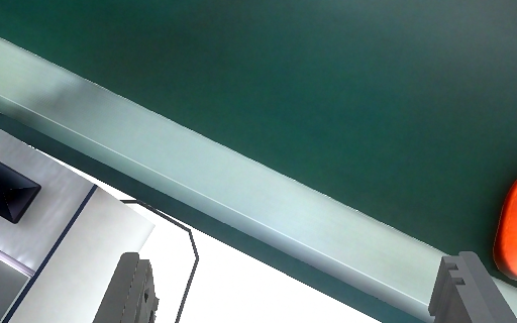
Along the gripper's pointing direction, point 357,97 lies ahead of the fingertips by 9.5 in.
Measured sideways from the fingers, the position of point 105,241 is 3.1 in to the left.
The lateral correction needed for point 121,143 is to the left.
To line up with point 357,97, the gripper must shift right.
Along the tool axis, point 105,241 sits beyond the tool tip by 3.7 in.
